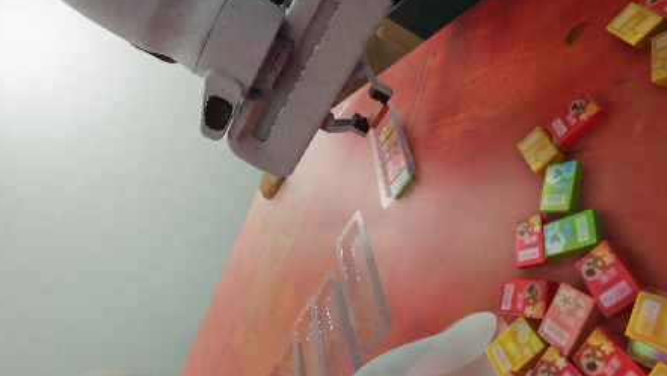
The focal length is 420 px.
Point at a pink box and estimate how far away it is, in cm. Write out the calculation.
Position in the image: (580, 317)
Endpoints: (556, 348), (584, 292)
Apparent span = √((584 - 556)² + (348 - 292)²) = 63 px
Actual span ≈ 2.5 cm
Depth = focal length · actual span / apparent span = 420 · 2.5 / 63 = 16.7 cm
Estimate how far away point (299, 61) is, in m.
0.363
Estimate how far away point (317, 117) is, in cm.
38.2
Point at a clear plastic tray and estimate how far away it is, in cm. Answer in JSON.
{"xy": [385, 194], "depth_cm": 35.3}
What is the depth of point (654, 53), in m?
0.187
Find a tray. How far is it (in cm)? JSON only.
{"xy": [310, 331], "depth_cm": 39.1}
